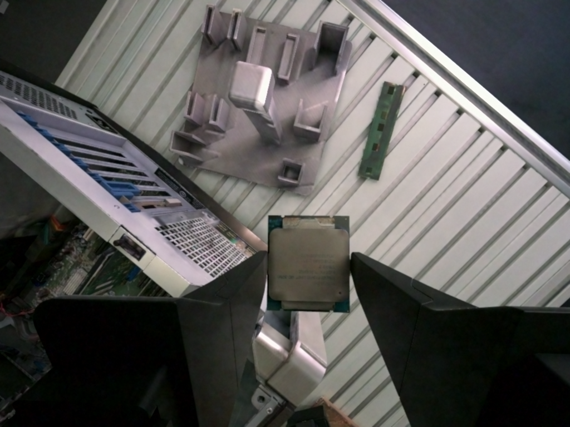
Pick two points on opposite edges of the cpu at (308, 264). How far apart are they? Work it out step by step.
Actual size ≈ 5.2 cm
Edge pixels: (308, 311), (309, 215)
Size in pixels = √((309 - 308)² + (311 - 215)²) = 96 px
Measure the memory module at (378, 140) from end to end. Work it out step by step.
Actual size ≈ 13.5 cm
Edge pixels: (367, 178), (395, 83)
Size in pixels = √((395 - 367)² + (178 - 83)²) = 99 px
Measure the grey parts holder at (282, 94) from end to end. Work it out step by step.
Actual size ≈ 22.1 cm
Edge pixels: (237, 178), (280, 24)
Size in pixels = √((280 - 237)² + (178 - 24)²) = 160 px
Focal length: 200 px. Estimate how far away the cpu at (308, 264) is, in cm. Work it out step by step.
Depth = focal length · actual size / size in pixels = 200 · 5.2 / 96 = 10.8 cm
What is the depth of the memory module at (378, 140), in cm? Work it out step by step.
Depth = focal length · actual size / size in pixels = 200 · 13.5 / 99 = 27.3 cm
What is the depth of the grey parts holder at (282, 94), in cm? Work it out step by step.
Depth = focal length · actual size / size in pixels = 200 · 22.1 / 160 = 27.6 cm
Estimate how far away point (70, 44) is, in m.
1.140
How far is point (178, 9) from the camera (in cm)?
29.6
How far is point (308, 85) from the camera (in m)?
0.284
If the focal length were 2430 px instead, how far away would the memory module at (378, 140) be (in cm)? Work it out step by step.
Depth = focal length · actual size / size in pixels = 2430 · 13.5 / 99 = 331.4 cm
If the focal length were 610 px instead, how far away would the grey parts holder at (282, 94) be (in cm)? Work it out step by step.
Depth = focal length · actual size / size in pixels = 610 · 22.1 / 160 = 84.3 cm
